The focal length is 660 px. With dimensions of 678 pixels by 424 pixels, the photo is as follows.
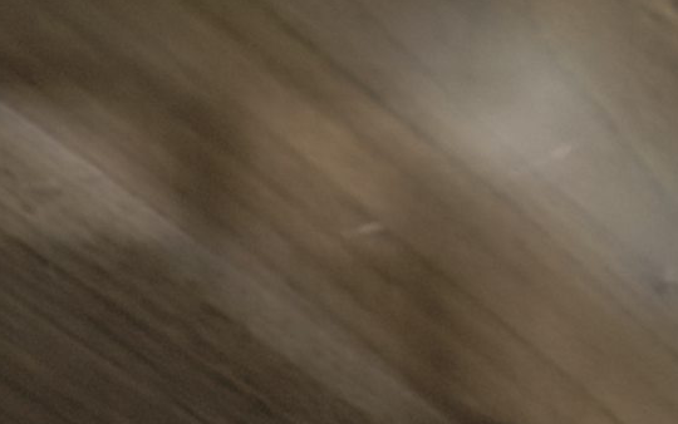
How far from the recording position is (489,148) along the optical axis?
0.382 ft

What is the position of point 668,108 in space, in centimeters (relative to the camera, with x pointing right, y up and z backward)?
(5.8, 1.8, -11.3)

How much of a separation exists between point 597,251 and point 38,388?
0.361ft

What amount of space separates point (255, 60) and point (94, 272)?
0.164ft

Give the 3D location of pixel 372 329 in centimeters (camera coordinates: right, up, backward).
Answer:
(0.6, -2.2, -12.5)

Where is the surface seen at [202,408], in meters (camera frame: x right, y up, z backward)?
(-0.026, -0.038, -0.131)

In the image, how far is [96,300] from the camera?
127mm

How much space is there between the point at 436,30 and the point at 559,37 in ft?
0.070

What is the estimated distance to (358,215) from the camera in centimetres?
12.0

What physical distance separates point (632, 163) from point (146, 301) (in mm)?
93

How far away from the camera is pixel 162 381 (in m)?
0.130

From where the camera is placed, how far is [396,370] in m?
0.127

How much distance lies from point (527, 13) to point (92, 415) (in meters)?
0.112

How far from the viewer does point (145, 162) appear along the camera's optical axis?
0.120 m

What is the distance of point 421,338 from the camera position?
0.410ft

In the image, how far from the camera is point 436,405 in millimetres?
128

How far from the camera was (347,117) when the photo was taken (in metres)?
0.117
